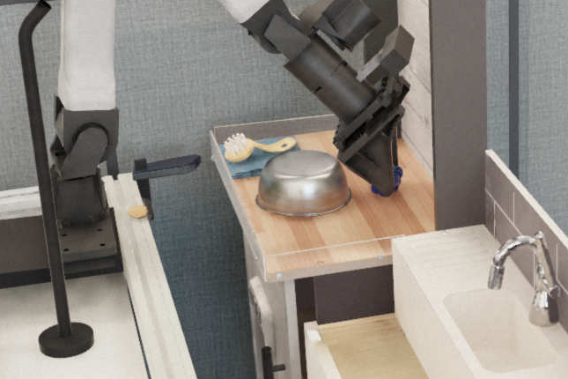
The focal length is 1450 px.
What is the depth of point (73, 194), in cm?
166.2
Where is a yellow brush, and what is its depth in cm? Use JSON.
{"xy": [234, 153], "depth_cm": 188.9}
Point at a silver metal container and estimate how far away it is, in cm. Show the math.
Position in the image: (306, 173)
Edge pixels: (259, 183), (347, 183)
Apparent size = 347 − 259 = 88 px
Real size ≈ 10.8 cm
Distance = focal length × real size / apparent size = 1450 × 10.8 / 88 = 178.0 cm
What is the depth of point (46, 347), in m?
1.559
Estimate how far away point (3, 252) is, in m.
1.665
